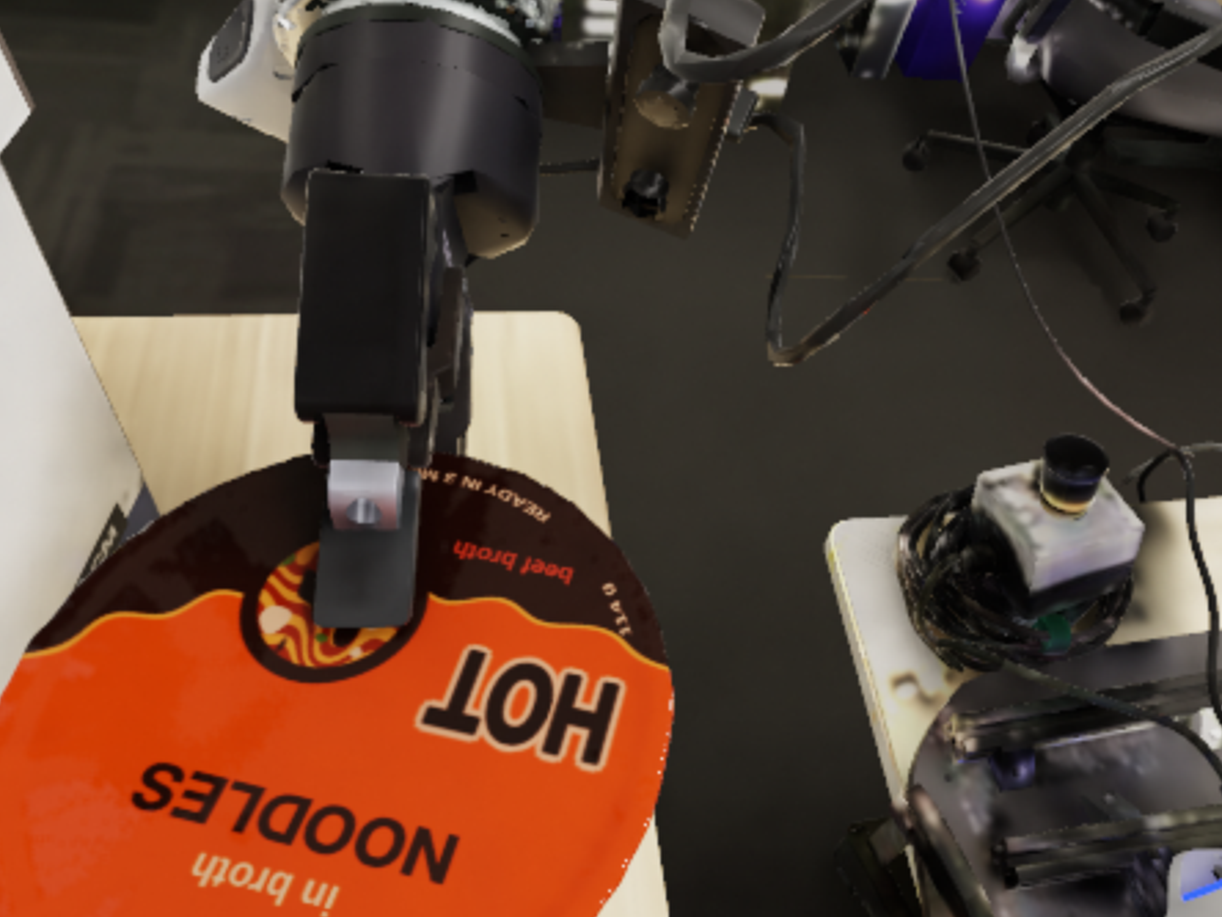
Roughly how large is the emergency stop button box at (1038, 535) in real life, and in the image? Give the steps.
Real size ~ 10.6 cm
Endpoints: (966, 572), (1119, 495)
Size in pixels = sqrt((1119 - 966)**2 + (572 - 495)**2) = 171 px
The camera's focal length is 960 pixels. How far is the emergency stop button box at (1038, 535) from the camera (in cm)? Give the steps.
Depth = focal length * real size / size in pixels = 960 * 10.6 / 171 = 59.5 cm
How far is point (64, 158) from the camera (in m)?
1.776
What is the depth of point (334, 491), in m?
0.223
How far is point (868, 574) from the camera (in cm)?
64.6
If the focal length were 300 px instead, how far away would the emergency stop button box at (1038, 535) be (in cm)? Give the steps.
Depth = focal length * real size / size in pixels = 300 * 10.6 / 171 = 18.6 cm
